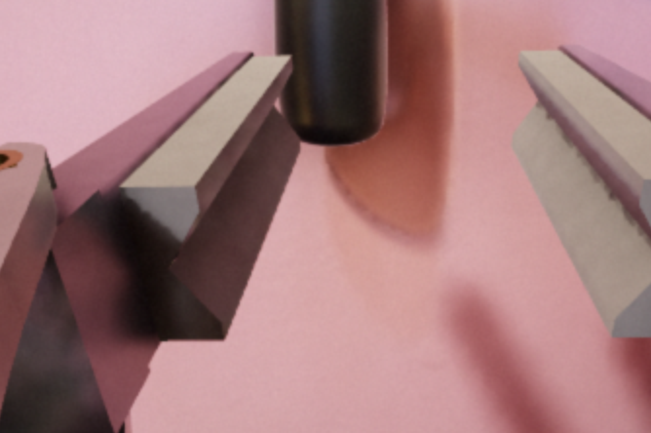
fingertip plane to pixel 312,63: 0.029 m.
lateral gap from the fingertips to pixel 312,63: 0.022 m left.
